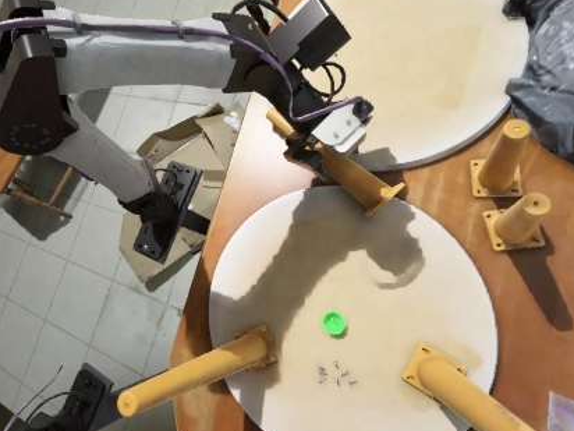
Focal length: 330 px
[INFO] distance camera to the yellow leg seen at column 521, row 214: 16in.
[INFO] camera-to-point at column 348, row 250 distance: 23in.
[INFO] the yellow leg seen at column 521, row 214 to the point at column 348, row 250 straight line: 9in.
